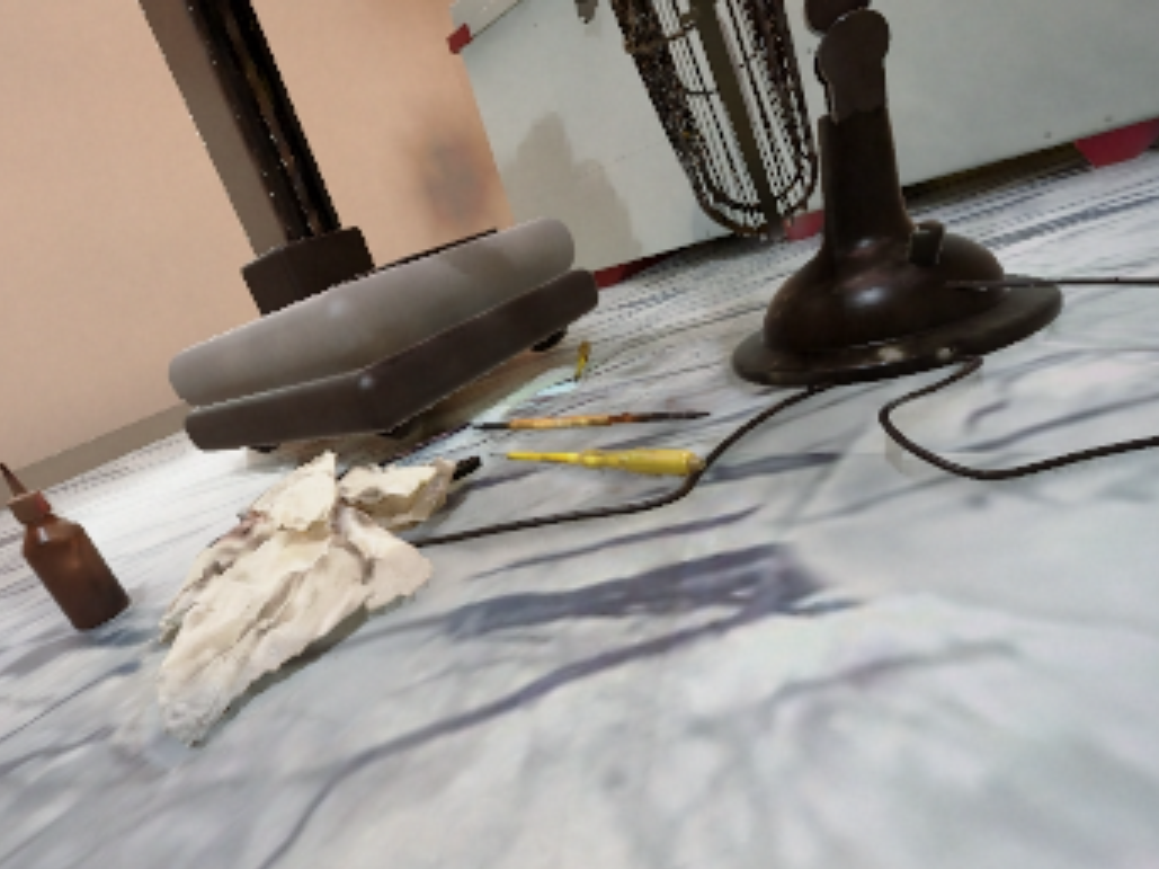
Give the depth of the white rag relative to the camera. I need it in millimetres. Number only.
381
Identify whichever of the brown bottle at 62,562 and the black wire fan cage lies farther from the camera.
brown bottle
The length of the brown bottle at 62,562 is what in millimetres? Number only.
99
